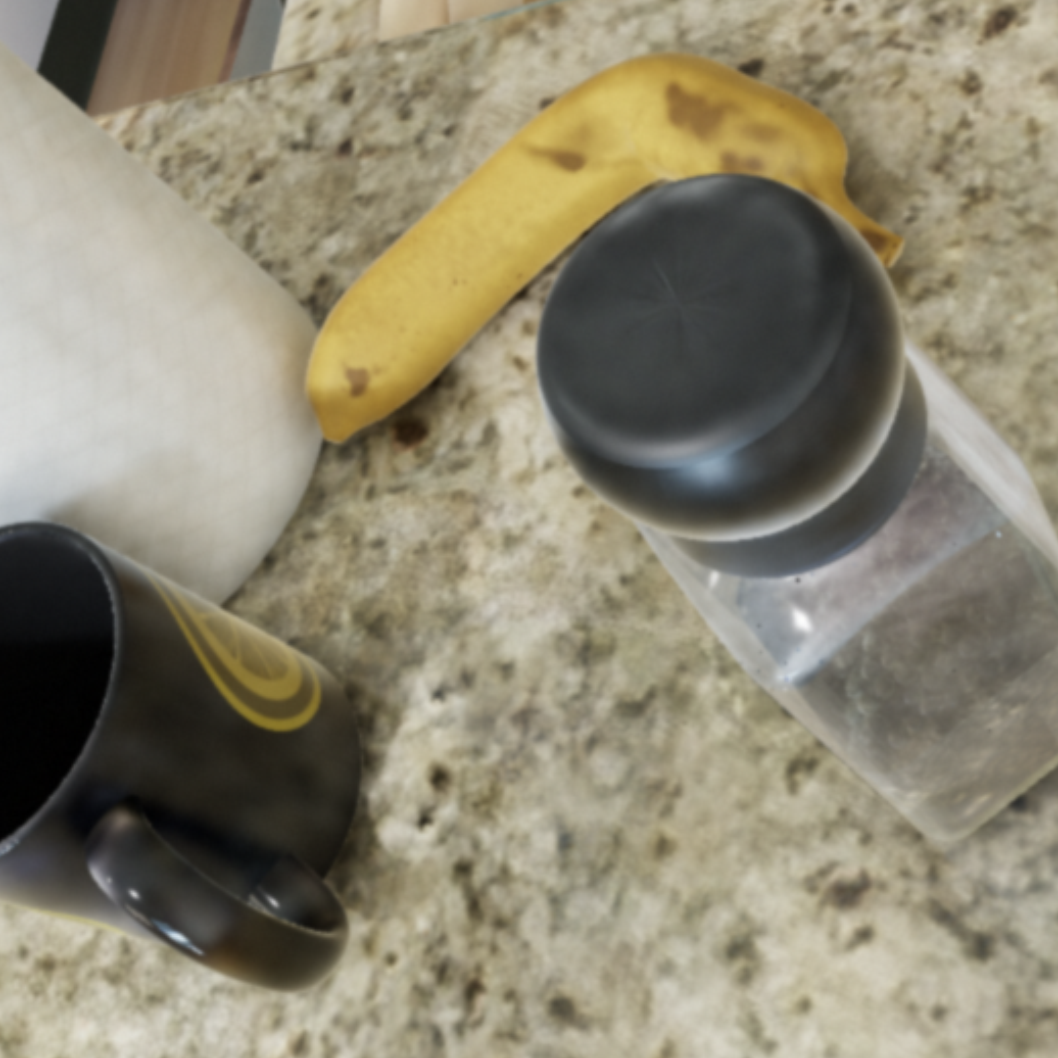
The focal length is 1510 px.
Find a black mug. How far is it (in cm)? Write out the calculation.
Pixel: (125, 781)
Edges: (88, 924), (193, 592)
Size in the image = √((193 - 88)² + (924 - 592)²) = 348 px
True size ≈ 8.0 cm
Distance = focal length · true size / size in the image = 1510 · 8.0 / 348 = 34.7 cm
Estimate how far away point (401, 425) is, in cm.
45.3
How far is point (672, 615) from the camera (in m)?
0.386
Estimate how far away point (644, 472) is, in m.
0.202
